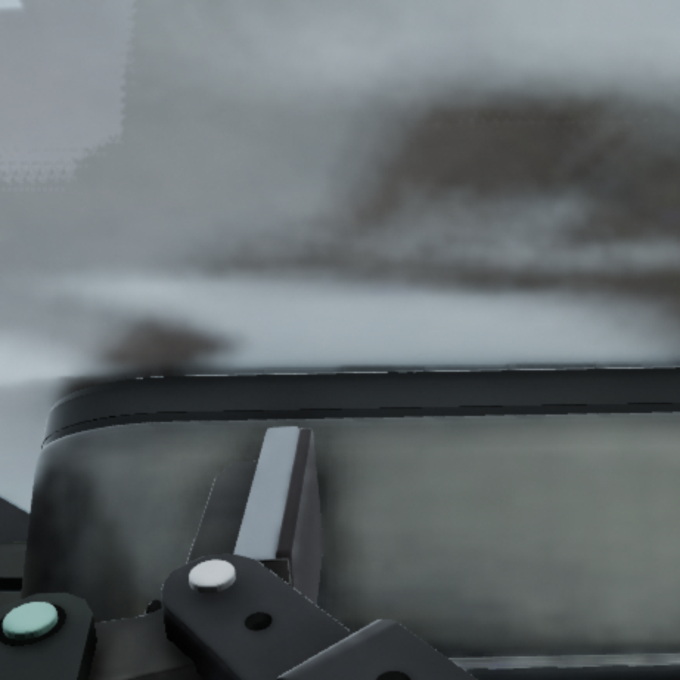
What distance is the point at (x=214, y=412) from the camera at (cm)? Maybe 16.9 cm.
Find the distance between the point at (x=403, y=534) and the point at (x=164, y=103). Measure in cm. Roughly 8.5 cm.
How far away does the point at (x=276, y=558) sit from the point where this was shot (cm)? That's 11.9 cm.
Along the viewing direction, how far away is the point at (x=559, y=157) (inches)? Depth: 4.3 in.
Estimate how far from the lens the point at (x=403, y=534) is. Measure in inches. That's 6.3 in.
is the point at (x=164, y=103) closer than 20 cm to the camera yes
